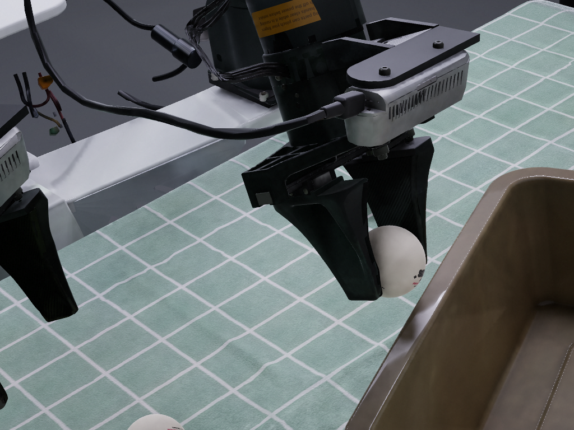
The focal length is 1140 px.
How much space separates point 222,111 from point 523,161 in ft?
0.93

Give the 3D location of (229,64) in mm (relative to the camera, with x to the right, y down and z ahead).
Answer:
(-54, -142, 1076)

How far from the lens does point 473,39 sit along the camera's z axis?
22.35 inches

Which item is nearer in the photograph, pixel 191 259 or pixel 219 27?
pixel 191 259

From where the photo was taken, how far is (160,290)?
2.787ft

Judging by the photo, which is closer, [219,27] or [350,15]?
[350,15]

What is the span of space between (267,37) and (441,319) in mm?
189

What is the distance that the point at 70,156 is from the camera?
3.865 feet

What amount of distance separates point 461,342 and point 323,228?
119 millimetres

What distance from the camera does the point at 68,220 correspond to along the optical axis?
44.23 inches

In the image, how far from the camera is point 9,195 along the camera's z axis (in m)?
0.53

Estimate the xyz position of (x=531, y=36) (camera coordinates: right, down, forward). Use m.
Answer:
(0.246, -0.180, 1.154)

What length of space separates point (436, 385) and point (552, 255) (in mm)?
177

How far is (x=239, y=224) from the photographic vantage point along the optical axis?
0.92 m

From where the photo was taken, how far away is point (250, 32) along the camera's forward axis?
3.340ft

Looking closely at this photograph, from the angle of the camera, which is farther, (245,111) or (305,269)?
(245,111)

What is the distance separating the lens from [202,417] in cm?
72.8
